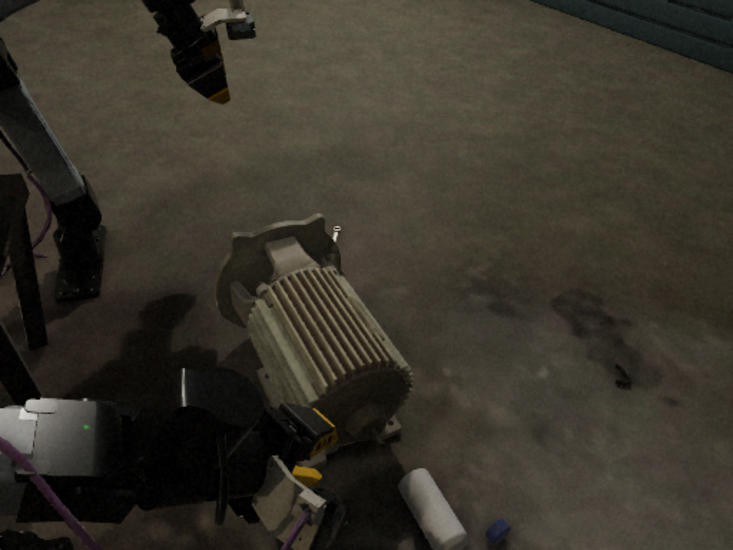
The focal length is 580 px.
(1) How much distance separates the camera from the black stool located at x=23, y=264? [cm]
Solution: 76.7 centimetres.
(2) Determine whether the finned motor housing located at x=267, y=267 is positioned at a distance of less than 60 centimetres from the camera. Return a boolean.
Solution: False
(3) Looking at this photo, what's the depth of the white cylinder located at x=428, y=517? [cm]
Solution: 67.6 centimetres.
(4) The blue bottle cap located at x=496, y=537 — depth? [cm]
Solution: 67.7 centimetres.
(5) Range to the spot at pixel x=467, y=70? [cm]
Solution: 187.4 centimetres.
